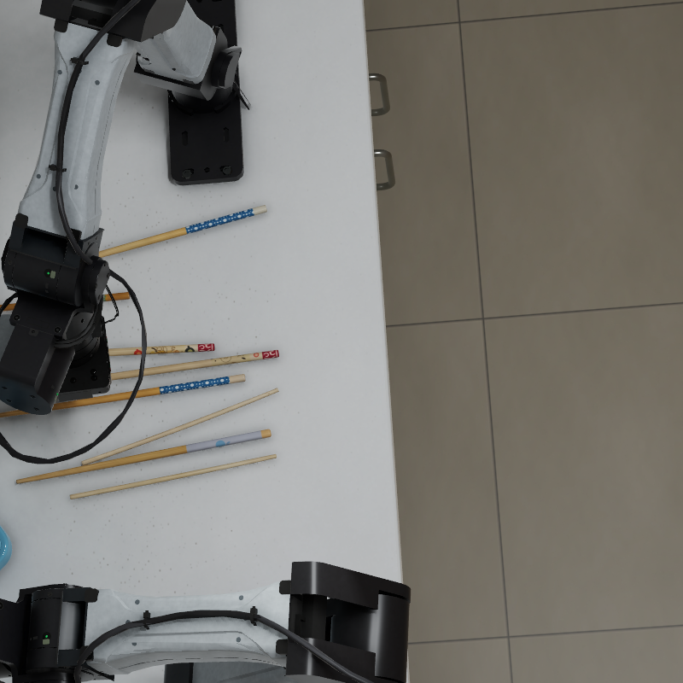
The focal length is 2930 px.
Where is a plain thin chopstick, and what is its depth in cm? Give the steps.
Pixel: (265, 457)
Endpoints: (70, 497), (276, 456)
Size in the image = sqrt((276 - 70)^2 + (497 - 456)^2) = 210 px
Actual size ≈ 19.7 cm
Depth = focal length * actual size / size in the image = 2930 * 19.7 / 210 = 274.9 cm
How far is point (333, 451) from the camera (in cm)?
273.4
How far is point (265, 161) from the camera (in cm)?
283.5
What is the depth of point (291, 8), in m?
2.88
